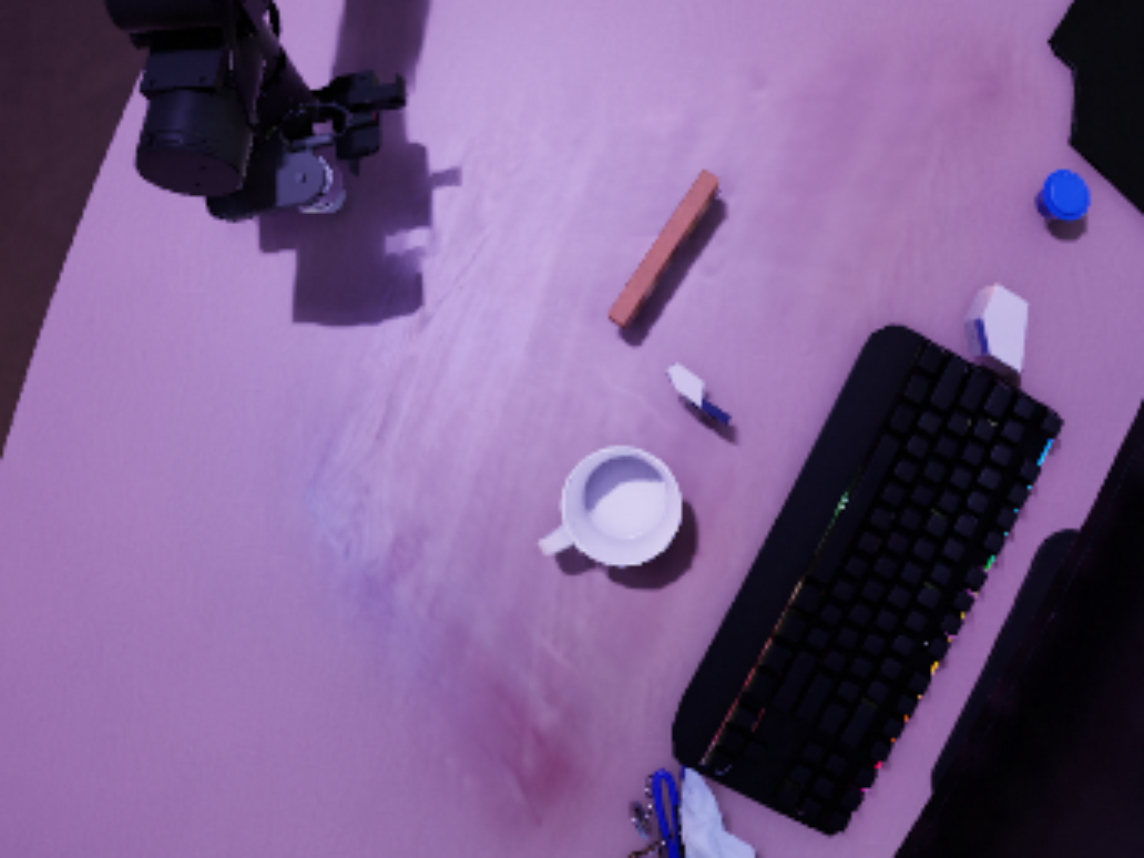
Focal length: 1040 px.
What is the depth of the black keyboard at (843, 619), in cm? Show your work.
True size ≈ 35.5 cm
Edge pixels: (751, 798), (974, 366)
Apparent size = √((974 - 751)² + (798 - 366)²) = 486 px
Distance from the camera = focal length · true size / apparent size = 1040 · 35.5 / 486 = 76.0 cm
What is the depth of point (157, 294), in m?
0.765
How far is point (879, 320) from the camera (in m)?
0.725
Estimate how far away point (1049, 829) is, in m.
0.527
